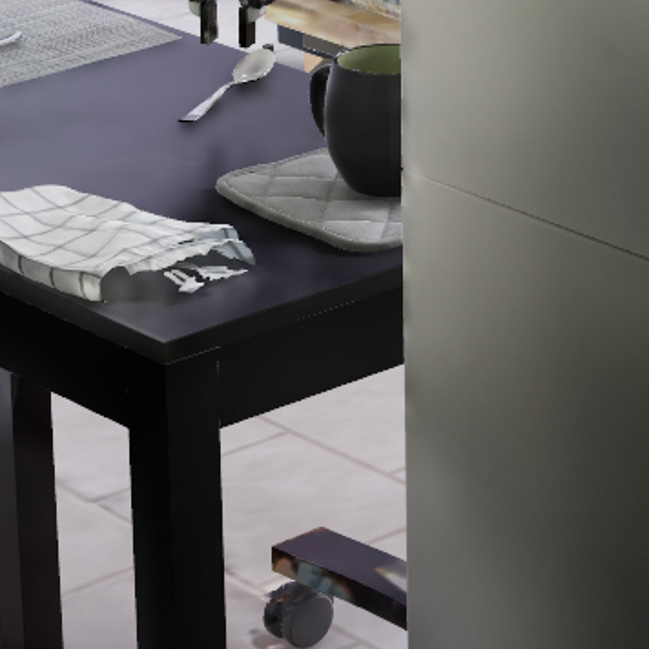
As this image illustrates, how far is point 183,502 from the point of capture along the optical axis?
8.407 feet

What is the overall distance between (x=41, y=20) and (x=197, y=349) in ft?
2.710

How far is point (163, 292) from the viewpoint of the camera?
2.578 metres

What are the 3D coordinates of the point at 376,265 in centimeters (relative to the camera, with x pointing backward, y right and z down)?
(-262.4, 4.0, -4.6)

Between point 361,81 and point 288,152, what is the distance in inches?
7.94

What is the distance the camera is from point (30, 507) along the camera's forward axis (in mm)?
3558

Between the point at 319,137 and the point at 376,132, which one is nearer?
the point at 376,132

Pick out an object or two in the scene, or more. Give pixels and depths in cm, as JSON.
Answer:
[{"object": "white checked towel", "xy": [26, 239], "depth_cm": 264.7}, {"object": "silver utensil", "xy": [247, 72], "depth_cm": 307.6}, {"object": "grey pot holder", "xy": [279, 197], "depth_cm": 274.3}]

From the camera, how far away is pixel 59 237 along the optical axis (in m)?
2.649

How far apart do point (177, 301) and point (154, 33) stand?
27.16 inches

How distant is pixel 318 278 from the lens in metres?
2.601

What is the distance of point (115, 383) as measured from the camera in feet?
8.435

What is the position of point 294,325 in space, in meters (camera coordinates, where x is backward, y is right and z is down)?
(-2.591, -0.023, 0.001)

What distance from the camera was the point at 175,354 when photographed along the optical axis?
2495 millimetres

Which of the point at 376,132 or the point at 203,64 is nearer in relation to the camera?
the point at 376,132

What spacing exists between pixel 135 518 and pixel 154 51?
68.9 centimetres

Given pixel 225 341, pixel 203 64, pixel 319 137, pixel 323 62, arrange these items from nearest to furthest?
pixel 225 341
pixel 319 137
pixel 203 64
pixel 323 62

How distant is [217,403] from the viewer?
8.393ft
